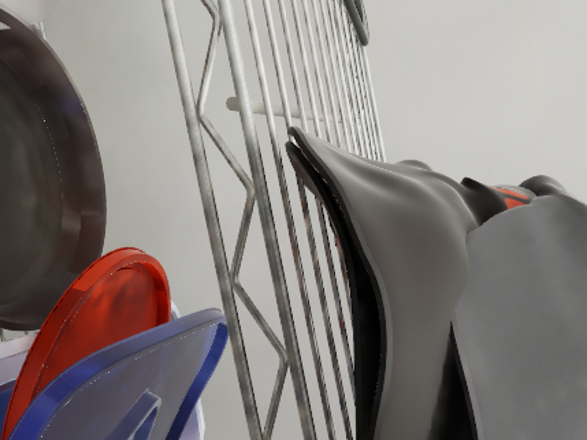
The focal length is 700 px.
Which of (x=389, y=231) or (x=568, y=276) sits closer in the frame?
(x=389, y=231)

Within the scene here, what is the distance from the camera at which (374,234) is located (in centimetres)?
18.2

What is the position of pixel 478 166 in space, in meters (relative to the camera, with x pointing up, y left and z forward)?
(0.068, -0.231, 0.872)

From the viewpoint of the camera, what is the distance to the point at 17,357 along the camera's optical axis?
0.555 meters

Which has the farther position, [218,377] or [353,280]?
[218,377]

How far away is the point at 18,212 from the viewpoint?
0.584 metres

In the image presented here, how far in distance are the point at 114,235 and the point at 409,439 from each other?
86.2 cm

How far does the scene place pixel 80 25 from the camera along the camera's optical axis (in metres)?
0.918

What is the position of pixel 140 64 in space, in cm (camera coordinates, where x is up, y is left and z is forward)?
(20.5, 20.2, 91.8)

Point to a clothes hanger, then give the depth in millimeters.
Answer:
(359, 10), 578 millimeters

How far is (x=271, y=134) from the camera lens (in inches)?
10.39

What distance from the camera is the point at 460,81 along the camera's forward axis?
0.847m

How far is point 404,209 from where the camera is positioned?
8.16 inches

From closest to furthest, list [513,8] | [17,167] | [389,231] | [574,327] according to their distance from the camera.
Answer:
1. [389,231]
2. [574,327]
3. [17,167]
4. [513,8]

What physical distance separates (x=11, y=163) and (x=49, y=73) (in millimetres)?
90

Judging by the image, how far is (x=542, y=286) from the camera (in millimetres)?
232

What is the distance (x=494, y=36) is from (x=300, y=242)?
359 mm

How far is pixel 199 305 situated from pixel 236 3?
42.1cm
